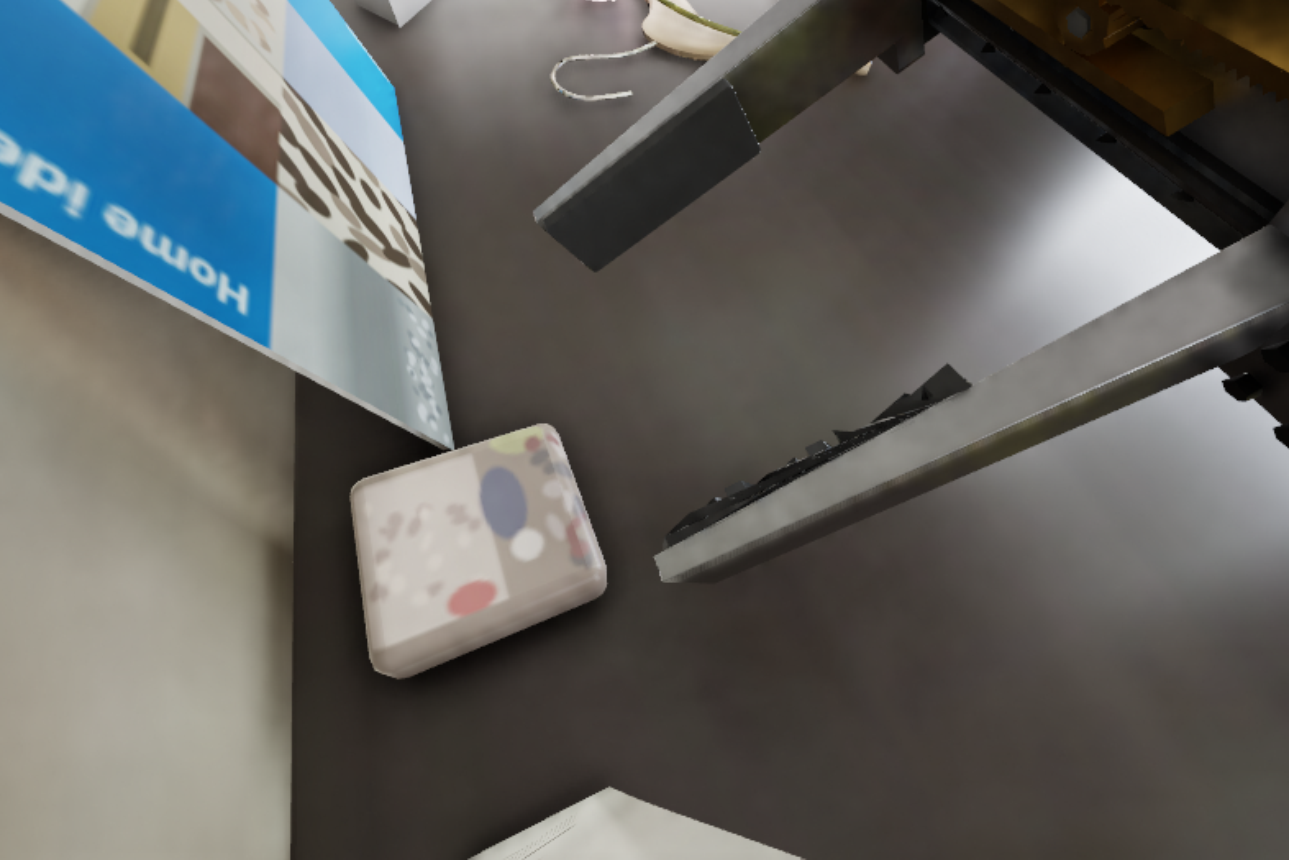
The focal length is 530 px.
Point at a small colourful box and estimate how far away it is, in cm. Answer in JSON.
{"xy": [445, 553], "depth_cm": 14.2}
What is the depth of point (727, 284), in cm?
23.7
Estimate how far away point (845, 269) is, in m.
0.249
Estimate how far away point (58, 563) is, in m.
0.086
